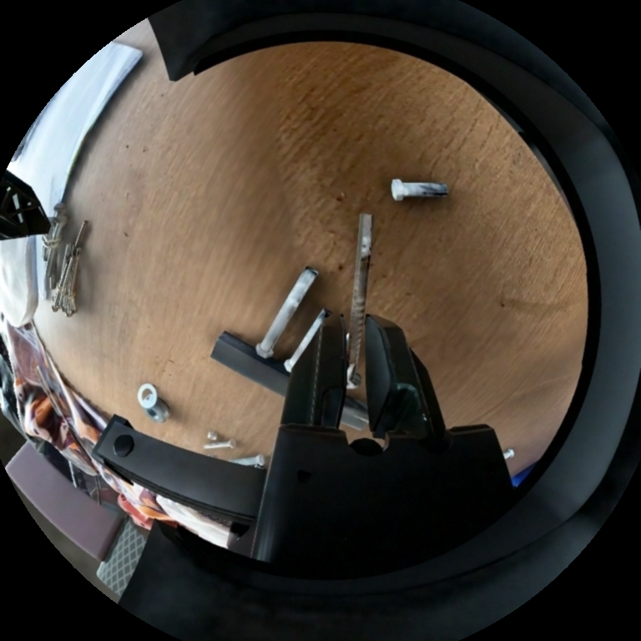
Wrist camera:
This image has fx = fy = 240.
Between the long screw seen at column 355, row 331 and the grey metal bar seen at column 270, row 379, the one that comes first in depth is the long screw.
Between the spot at column 392, row 360 and the spot at column 89, row 451, the one that lies farther from the camera is the spot at column 89, row 451.
The range from the camera to the spot at column 300, row 504 is 2 cm.
The spot at column 266, row 376 sits 15 cm from the camera.
From the look of it, the spot at column 313, row 342 is 8 cm from the camera.
